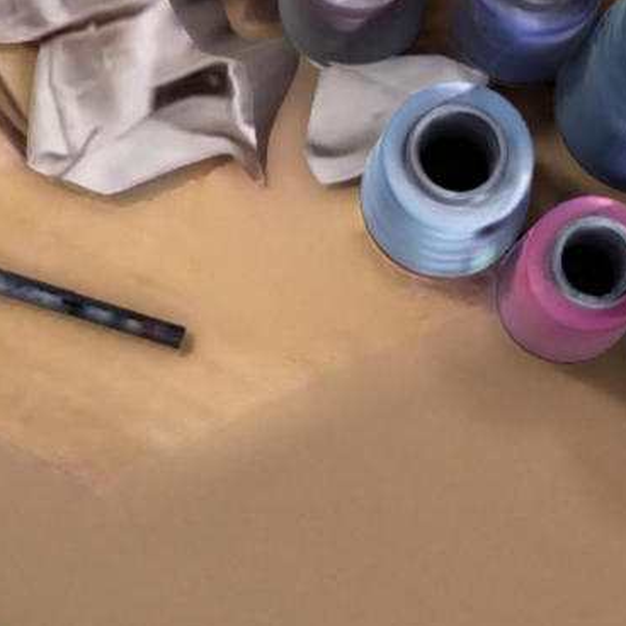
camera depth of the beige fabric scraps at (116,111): 1046 mm
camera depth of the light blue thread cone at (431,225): 951 mm
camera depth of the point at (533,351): 1043 mm
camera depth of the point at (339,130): 1052 mm
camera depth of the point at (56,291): 1053 mm
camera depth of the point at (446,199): 941 mm
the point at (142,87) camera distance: 1045 mm
